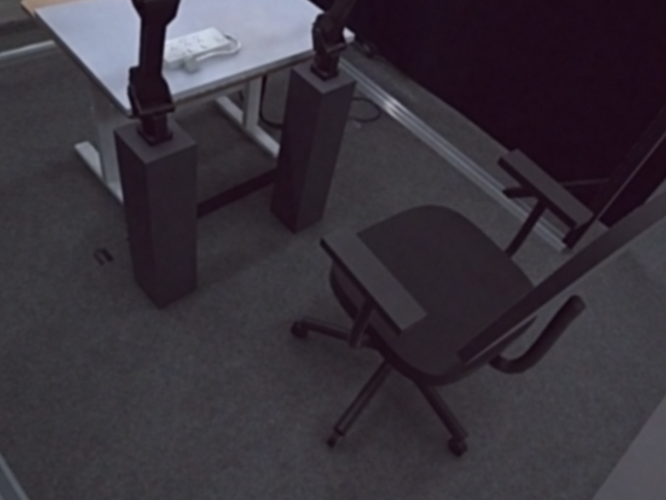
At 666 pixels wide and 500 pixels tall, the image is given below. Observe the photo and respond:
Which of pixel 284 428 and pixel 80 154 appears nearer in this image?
pixel 284 428

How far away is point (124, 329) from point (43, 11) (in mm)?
931

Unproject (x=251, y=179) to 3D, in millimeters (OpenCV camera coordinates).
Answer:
(-318, -273, 2232)

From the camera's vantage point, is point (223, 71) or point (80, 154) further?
point (80, 154)

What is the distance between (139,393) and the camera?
63.55 inches

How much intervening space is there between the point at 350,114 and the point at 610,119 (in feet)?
3.539

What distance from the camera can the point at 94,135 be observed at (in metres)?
2.226

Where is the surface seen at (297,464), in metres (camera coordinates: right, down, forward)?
(-0.099, 0.593, 1.569)

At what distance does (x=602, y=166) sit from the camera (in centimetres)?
233.8

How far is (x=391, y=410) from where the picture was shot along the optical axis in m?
1.723

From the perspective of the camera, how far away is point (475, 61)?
2573 millimetres

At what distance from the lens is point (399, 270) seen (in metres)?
1.446

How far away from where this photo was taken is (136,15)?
1695mm

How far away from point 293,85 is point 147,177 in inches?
22.49

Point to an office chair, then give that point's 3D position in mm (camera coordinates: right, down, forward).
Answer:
[425,314], at (181, 125, 1105)

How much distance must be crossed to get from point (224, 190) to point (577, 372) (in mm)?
1425

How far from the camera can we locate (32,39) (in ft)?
8.277

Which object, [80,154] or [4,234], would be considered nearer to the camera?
[4,234]
